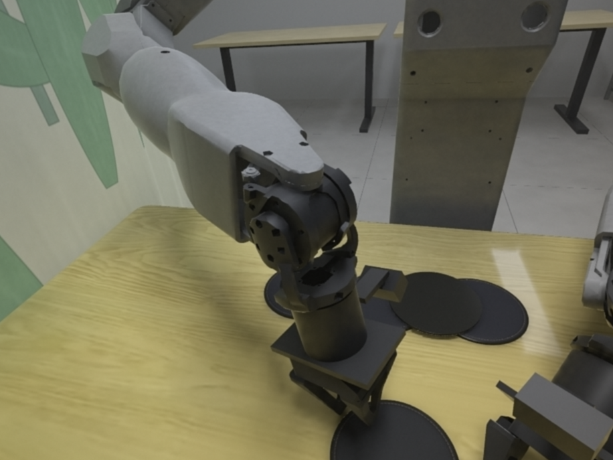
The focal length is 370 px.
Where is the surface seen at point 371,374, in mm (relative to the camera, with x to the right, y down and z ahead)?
(49, 109, 281)

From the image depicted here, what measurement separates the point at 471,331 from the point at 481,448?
138 mm

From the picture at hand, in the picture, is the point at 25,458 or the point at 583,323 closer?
the point at 25,458

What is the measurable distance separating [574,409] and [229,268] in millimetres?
462

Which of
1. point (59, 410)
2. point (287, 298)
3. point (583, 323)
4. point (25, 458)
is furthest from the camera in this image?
point (583, 323)

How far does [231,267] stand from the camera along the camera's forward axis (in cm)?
58.6

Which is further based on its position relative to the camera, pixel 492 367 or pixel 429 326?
pixel 429 326

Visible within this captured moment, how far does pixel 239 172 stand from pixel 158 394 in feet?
0.89

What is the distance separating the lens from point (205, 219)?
2.340ft

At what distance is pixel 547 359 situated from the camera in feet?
1.36

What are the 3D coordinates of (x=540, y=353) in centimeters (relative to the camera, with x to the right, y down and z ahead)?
(26.1, 13.8, 42.2)

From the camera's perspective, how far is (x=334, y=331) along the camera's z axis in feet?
0.95

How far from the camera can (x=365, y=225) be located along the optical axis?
2.169ft

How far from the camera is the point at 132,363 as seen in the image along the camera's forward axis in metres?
0.44

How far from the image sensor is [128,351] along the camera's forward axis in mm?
459

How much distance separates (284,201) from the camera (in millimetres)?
241

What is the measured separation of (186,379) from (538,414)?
0.34 m
